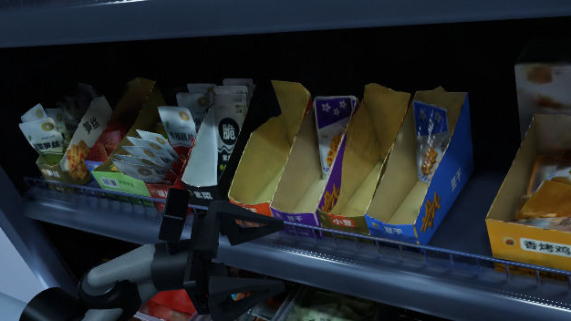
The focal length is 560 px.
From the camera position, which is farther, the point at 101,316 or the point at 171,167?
the point at 171,167

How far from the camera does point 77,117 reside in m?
1.118

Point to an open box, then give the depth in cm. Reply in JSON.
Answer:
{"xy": [71, 168], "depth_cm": 107.1}

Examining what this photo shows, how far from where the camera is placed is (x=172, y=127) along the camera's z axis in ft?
3.025

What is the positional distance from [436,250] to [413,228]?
3.9cm

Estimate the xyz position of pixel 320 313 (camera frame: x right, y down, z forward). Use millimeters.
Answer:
(66, 285, 1057)

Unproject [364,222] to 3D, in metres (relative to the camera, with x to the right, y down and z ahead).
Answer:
(0.100, 0.079, 0.711)

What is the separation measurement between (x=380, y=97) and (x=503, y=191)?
0.788ft

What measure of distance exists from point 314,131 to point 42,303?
0.439m

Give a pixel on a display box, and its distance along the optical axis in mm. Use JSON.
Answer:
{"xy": [377, 129], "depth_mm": 843}

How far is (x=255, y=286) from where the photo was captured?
603 millimetres

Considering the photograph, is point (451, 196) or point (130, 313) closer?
point (130, 313)

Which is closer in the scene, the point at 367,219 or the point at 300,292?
the point at 367,219

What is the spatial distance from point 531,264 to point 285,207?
340 mm

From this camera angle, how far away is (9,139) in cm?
116.3

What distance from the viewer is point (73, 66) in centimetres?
126.2

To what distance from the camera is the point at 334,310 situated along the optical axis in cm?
104.5

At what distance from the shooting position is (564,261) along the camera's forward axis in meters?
0.578

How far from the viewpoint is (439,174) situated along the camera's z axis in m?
0.692
